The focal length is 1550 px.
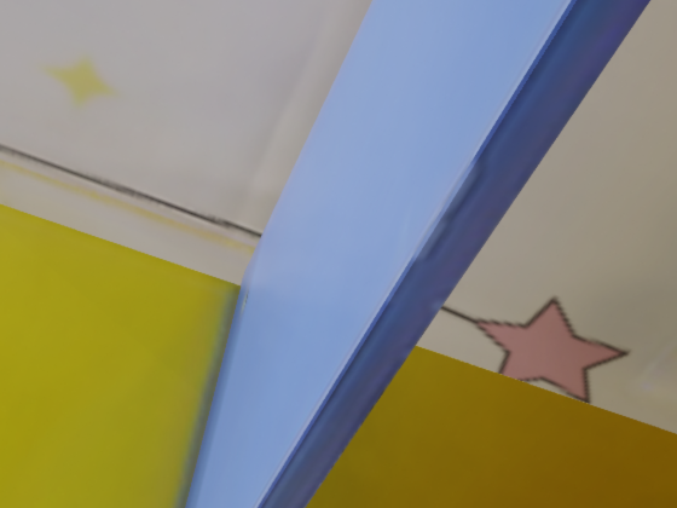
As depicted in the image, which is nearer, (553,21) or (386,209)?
(553,21)

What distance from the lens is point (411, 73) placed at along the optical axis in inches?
16.79

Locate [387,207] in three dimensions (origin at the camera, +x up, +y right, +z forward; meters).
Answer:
(0.012, 0.013, 0.398)

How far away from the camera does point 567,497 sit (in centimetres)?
70.3

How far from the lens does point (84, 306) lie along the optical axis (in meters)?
0.688

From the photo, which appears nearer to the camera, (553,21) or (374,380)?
(553,21)

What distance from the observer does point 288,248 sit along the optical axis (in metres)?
0.581

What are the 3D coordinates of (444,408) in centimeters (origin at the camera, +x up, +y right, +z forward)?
(-7.0, 4.8, 71.0)

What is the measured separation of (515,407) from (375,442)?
0.240 feet

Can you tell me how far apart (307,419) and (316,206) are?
136 millimetres

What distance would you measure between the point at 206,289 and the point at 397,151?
12.29 inches

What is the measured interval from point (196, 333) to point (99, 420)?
0.201 ft

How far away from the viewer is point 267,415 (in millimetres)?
496

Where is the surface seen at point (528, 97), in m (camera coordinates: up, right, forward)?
(0.030, 0.037, 0.298)

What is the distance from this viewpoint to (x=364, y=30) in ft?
1.835

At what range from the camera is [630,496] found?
712 millimetres

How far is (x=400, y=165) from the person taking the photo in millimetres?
398

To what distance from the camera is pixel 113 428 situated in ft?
2.173

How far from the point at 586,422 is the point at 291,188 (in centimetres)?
19.5

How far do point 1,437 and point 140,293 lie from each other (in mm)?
92
